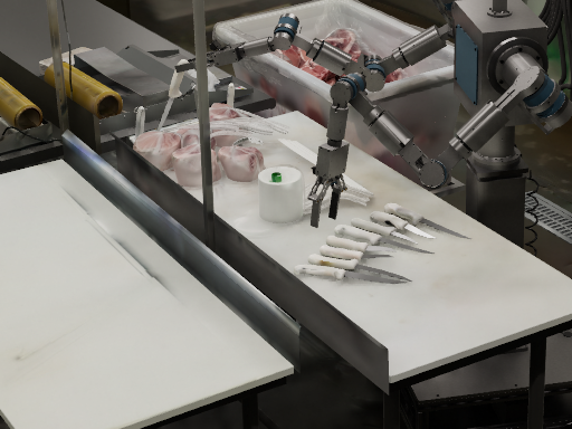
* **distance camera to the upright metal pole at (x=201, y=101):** 427 centimetres
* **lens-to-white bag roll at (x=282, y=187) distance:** 451 centimetres
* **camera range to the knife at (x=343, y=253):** 435 centimetres
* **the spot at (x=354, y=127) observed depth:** 519 centimetres
